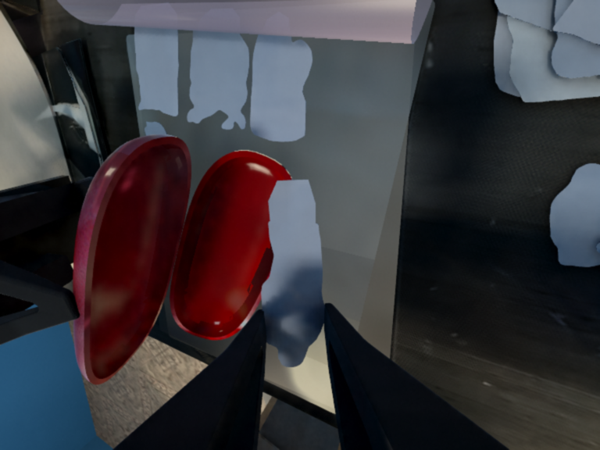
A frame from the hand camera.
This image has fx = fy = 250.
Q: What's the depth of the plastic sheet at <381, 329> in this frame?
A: Looks like 7.0 in.
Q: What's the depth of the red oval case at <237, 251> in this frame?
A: Looks like 7.8 in.
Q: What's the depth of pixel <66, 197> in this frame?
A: Looks like 6.8 in.
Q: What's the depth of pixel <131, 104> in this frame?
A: Looks like 8.9 in.
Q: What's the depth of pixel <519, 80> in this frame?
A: Looks like 4.6 in.
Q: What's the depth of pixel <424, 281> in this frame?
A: Looks like 6.4 in.
